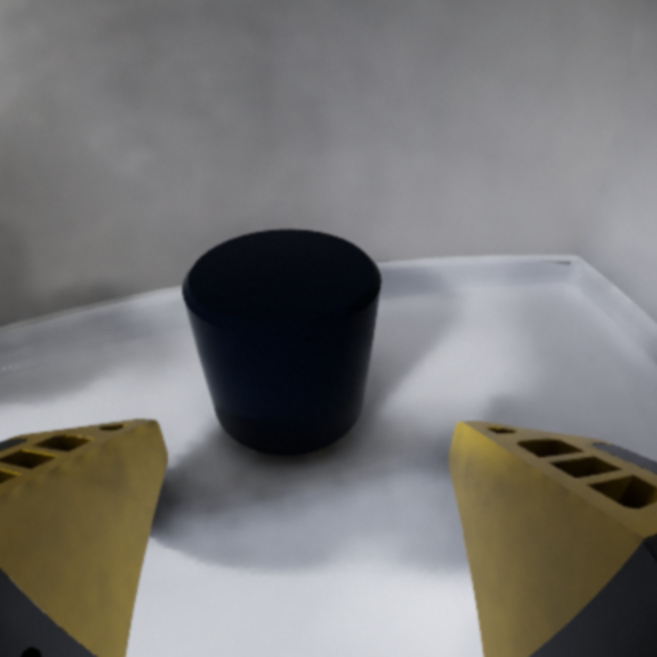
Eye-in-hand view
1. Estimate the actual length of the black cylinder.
approximately 0.067 metres
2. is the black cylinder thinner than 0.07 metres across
yes
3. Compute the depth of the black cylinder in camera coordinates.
approximately 0.078 metres
